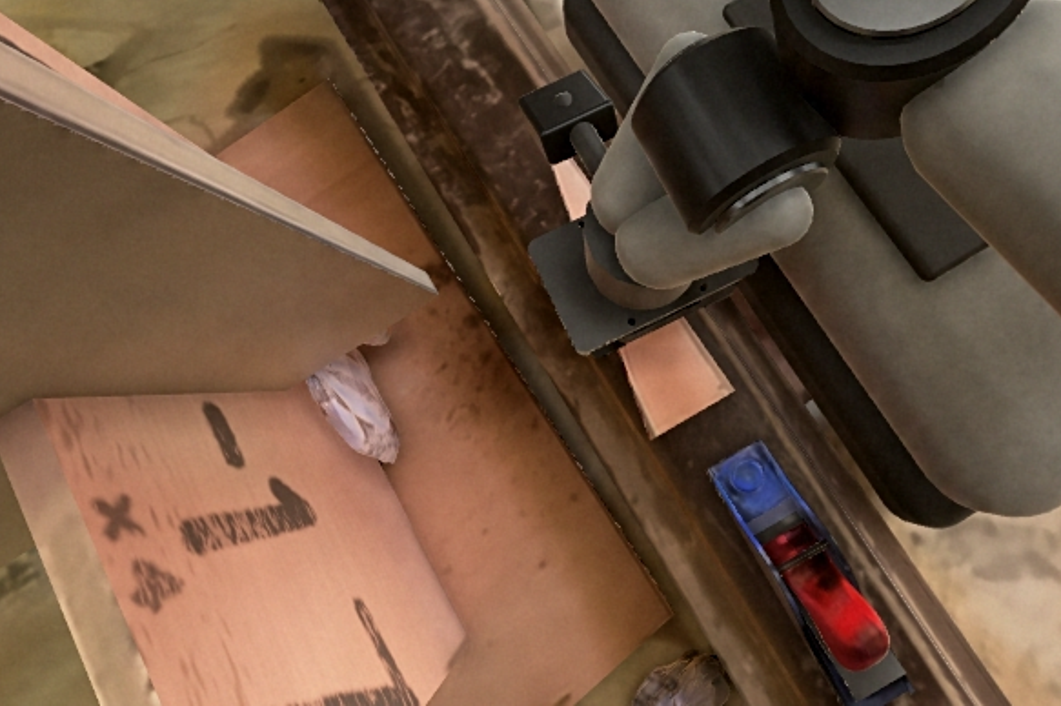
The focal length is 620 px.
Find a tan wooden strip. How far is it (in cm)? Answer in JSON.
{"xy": [659, 383], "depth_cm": 39.1}
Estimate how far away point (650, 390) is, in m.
0.390
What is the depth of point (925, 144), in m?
0.167
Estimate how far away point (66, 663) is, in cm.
50.8
